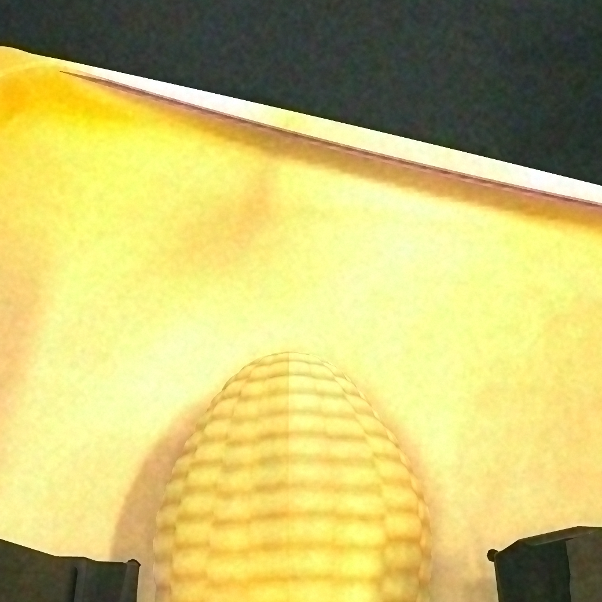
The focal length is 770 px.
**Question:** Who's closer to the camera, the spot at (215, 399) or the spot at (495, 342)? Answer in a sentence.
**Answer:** For the spot at (215, 399) versus the spot at (495, 342), closer to the camera is the spot at (215, 399).

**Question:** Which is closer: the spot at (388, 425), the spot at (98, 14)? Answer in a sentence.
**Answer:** Of the spot at (388, 425) and the spot at (98, 14), the camera is closer to the spot at (388, 425).

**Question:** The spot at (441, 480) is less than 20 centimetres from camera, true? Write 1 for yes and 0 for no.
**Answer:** 1

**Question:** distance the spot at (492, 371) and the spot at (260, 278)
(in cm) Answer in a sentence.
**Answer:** The estimated distance from the spot at (260, 278) to the spot at (492, 371) is 5.0 centimetres.

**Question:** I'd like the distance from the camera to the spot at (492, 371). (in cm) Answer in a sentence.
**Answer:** From the viewpoint of this photo, the spot at (492, 371) is 14.9 centimetres away.

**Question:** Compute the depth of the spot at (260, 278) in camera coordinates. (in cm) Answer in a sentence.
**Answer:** The camera depth at the spot at (260, 278) is 15.9 centimetres.

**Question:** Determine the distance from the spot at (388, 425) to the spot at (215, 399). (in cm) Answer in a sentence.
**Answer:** The Euclidean distance from the spot at (388, 425) to the spot at (215, 399) measures 4.1 centimetres.

